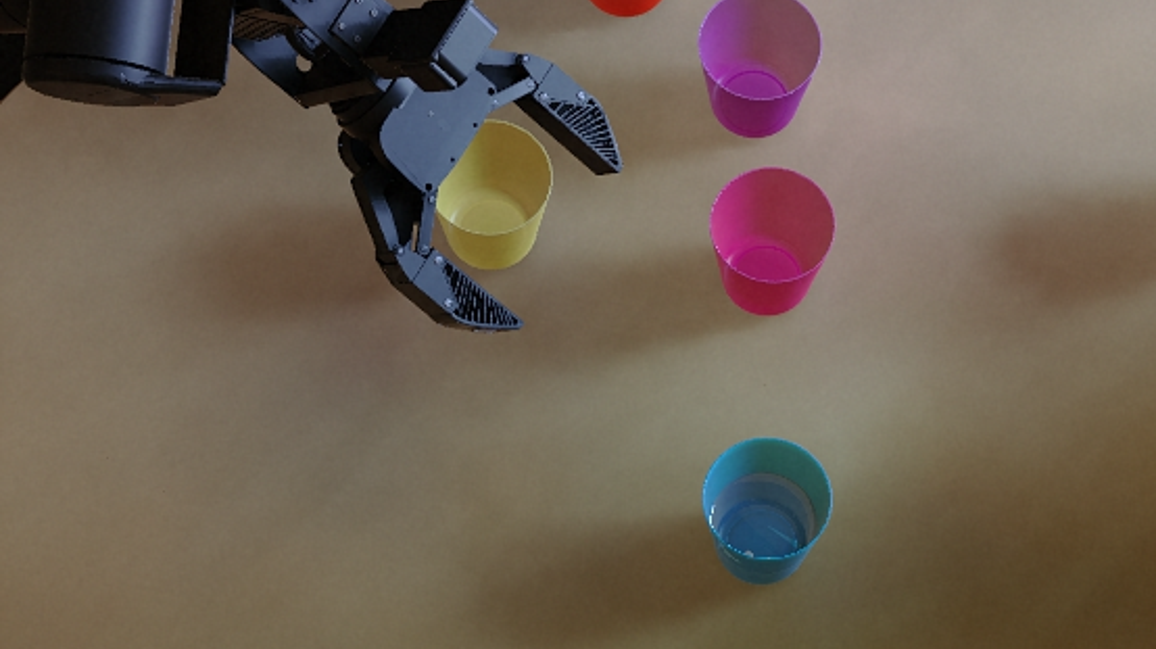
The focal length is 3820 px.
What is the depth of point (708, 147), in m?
2.46
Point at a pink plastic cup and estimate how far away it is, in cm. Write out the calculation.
Pixel: (762, 220)
Opposite edges: (733, 302), (797, 173)
Apparent size = √((797 - 733)² + (302 - 173)²) = 144 px
Actual size ≈ 9.5 cm
Depth = focal length × actual size / apparent size = 3820 × 9.5 / 144 = 252.0 cm
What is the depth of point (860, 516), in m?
2.38
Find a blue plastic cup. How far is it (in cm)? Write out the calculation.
Pixel: (777, 487)
Opposite edges: (767, 438), (767, 583)
Apparent size = 583 - 438 = 145 px
Actual size ≈ 9.3 cm
Depth = focal length × actual size / apparent size = 3820 × 9.3 / 145 = 245.0 cm
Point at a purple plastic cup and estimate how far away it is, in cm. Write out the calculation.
Pixel: (741, 63)
Opposite edges: (699, 35), (807, 85)
Apparent size = √((807 - 699)² + (85 - 35)²) = 119 px
Actual size ≈ 7.8 cm
Depth = focal length × actual size / apparent size = 3820 × 7.8 / 119 = 250.4 cm
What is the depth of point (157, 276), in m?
2.40
